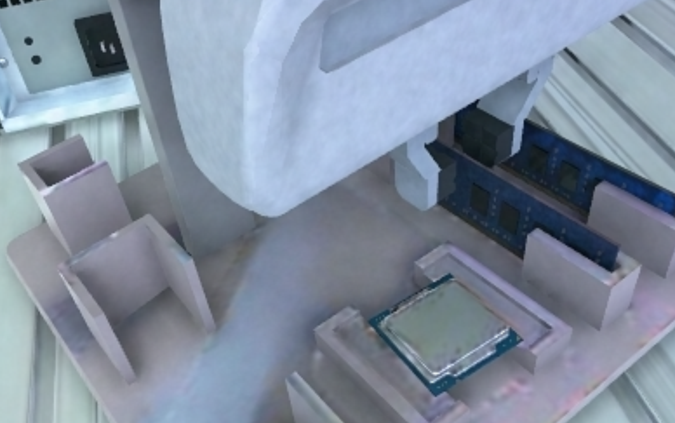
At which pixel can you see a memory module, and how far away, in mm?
(552, 152), 290 mm

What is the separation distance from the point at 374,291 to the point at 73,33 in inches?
8.76

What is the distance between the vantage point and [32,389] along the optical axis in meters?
0.262

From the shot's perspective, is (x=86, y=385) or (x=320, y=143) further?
(x=86, y=385)

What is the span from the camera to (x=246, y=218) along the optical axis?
0.300 metres

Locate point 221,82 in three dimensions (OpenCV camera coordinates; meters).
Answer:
(-0.029, -0.032, 0.177)

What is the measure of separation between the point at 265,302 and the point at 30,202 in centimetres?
14.7

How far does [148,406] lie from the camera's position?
0.244m

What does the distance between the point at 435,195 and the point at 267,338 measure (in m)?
0.082

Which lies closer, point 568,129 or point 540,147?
point 540,147

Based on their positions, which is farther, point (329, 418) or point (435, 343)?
point (435, 343)

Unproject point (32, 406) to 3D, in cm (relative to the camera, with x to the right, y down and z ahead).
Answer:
(-11.5, 7.3, 25.8)

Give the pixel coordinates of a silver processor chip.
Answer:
(465,329)

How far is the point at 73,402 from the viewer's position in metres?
0.255

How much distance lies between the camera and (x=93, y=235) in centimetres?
29.5

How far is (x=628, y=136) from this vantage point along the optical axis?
34.2cm

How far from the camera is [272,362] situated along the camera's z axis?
254 mm

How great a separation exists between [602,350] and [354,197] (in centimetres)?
11.9

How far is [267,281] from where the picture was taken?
28.3 centimetres
